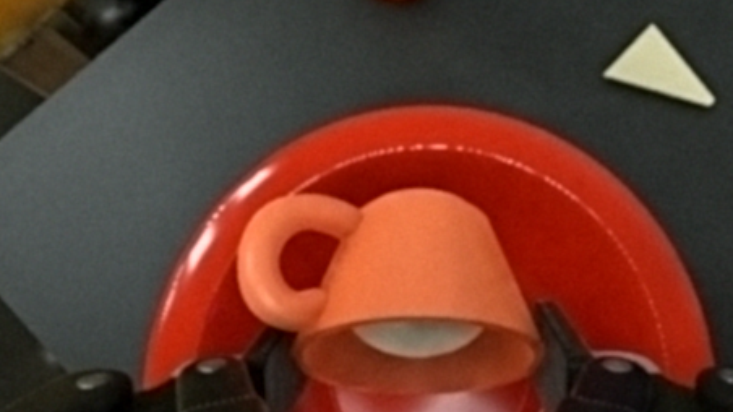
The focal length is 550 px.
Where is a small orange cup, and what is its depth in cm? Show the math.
Position in the image: (417, 273)
Endpoints: (246, 300), (517, 287)
Apparent size = √((517 − 246)² + (300 − 287)²) = 271 px
Physical size ≈ 6.0 cm
Distance from the camera = focal length × physical size ÷ apparent size = 550 × 6.0 ÷ 271 = 12.2 cm
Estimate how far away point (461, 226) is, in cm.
13.5
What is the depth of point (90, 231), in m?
0.231
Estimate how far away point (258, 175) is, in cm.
18.5
